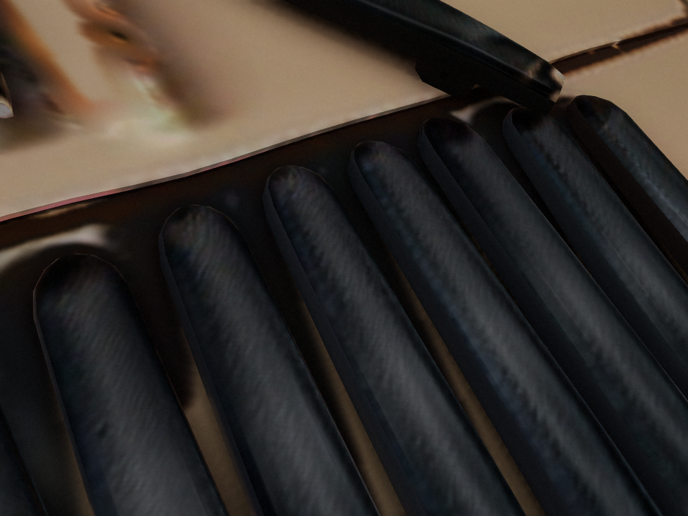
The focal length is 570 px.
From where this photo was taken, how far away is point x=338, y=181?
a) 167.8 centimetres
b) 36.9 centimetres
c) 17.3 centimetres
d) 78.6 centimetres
c

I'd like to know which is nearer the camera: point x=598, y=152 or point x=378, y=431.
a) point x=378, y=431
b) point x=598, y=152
a

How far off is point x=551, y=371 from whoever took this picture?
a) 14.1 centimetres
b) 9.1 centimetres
a

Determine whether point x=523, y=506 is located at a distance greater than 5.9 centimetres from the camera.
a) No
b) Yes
b

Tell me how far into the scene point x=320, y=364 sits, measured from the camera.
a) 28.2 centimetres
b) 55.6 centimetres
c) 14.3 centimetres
c

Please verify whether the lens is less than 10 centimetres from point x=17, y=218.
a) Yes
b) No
b

